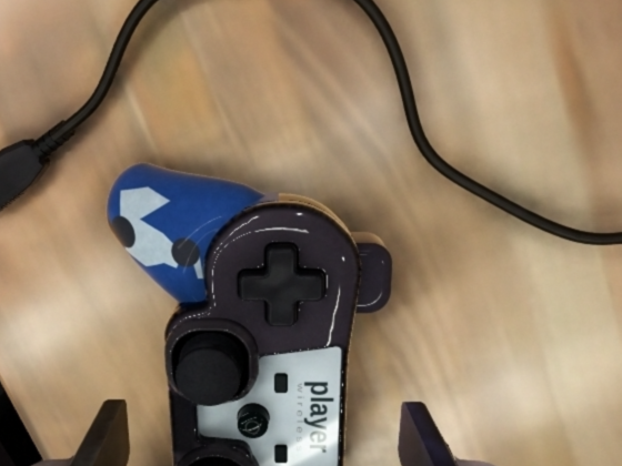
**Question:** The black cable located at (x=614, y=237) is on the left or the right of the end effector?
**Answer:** right

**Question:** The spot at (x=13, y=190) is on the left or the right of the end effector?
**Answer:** left

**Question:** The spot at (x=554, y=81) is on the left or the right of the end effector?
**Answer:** right

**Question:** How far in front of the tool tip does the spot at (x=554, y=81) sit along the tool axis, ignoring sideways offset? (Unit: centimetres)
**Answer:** 1.9

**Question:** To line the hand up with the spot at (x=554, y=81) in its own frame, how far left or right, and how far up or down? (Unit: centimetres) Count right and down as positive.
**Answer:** 9.2, -10.5

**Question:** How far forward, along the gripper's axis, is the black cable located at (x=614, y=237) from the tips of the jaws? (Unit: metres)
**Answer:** 0.006

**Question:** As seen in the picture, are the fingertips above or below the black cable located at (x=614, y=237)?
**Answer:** below

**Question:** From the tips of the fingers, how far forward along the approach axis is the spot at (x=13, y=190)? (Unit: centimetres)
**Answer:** 3.2

